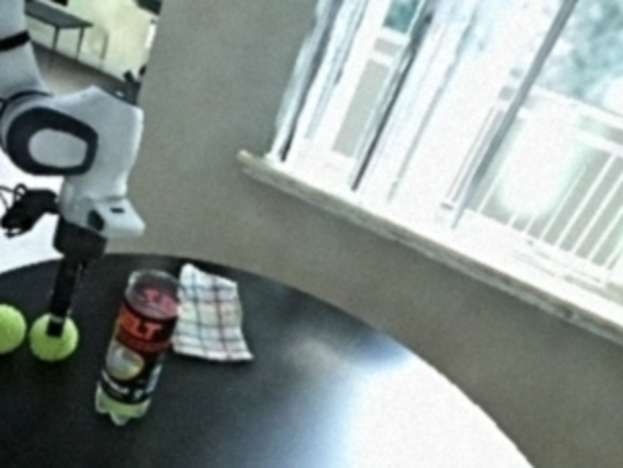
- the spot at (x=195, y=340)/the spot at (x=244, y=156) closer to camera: spot at (x=195, y=340)
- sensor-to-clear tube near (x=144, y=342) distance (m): 0.8
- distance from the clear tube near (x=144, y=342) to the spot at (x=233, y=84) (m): 0.9
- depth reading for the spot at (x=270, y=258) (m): 1.7
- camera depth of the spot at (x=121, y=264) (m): 1.2
